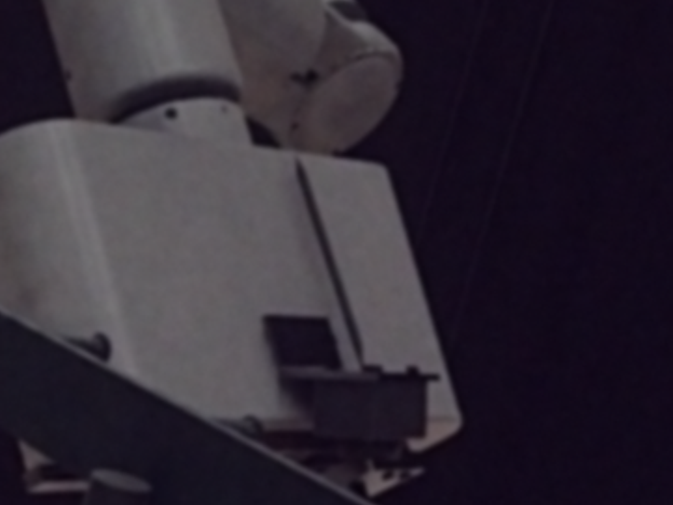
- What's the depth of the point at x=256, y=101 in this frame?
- 82.0 centimeters
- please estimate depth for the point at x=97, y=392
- 41.5 centimeters
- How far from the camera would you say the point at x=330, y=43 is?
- 86.7 centimeters
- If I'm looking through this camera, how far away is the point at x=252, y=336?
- 58.0 centimeters
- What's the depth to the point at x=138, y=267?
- 55.6 centimeters
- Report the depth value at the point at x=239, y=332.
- 57.6 centimeters
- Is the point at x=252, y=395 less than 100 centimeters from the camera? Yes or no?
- Yes
